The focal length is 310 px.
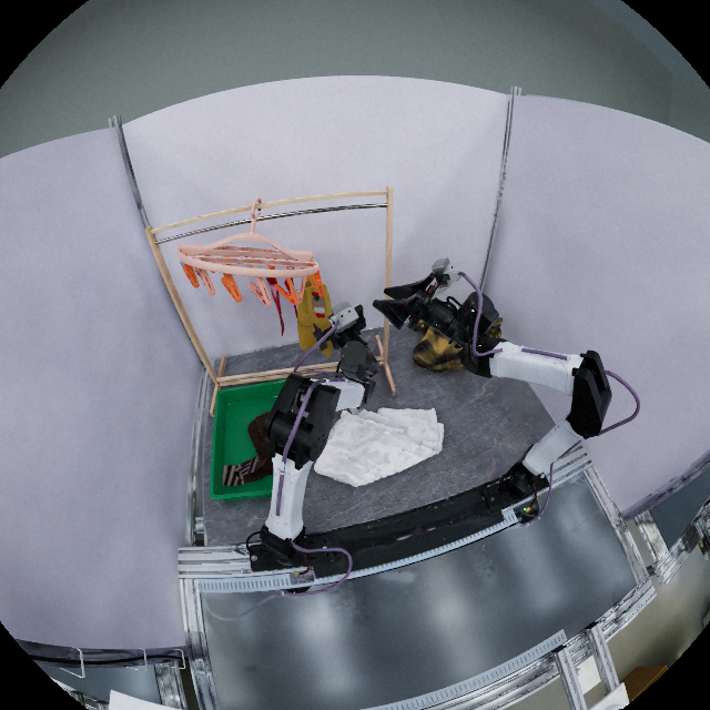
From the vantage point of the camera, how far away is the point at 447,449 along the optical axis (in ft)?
2.673

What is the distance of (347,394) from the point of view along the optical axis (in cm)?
59.7

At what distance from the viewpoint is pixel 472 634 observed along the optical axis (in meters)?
0.447

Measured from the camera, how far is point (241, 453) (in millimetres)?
825

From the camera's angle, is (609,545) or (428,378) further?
(428,378)

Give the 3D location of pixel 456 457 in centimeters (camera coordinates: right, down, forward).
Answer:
(28.5, 28.8, 79.5)

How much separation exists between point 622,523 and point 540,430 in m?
0.423

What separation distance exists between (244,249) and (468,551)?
98.7 cm

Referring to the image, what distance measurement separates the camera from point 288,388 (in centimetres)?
49.5

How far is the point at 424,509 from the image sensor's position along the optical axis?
694mm

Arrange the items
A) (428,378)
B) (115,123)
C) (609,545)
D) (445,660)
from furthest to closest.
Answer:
1. (428,378)
2. (609,545)
3. (115,123)
4. (445,660)

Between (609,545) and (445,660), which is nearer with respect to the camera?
(445,660)

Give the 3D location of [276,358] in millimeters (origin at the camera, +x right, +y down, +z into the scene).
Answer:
(-288, 14, 1103)

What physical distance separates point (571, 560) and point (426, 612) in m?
0.406

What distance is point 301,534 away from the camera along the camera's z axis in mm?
537

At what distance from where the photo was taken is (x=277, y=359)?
3.605 feet

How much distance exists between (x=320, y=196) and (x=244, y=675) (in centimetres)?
111.5
